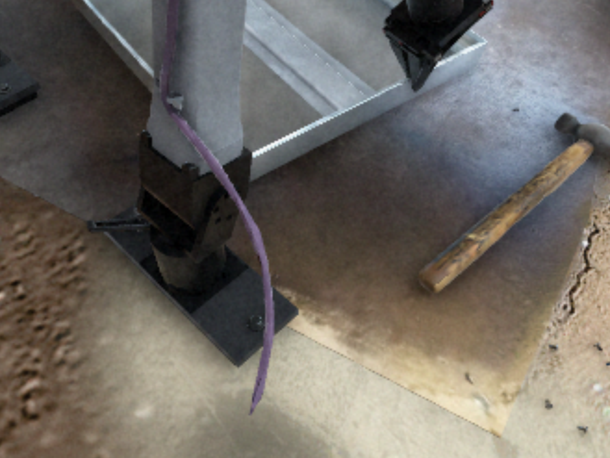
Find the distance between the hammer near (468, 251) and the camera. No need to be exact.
The depth is 57 centimeters.
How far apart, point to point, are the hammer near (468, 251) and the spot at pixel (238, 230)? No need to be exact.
23 centimeters
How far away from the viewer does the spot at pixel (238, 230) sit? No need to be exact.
Its depth is about 61 centimeters.
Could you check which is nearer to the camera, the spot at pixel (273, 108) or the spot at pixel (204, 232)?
The spot at pixel (204, 232), I think.
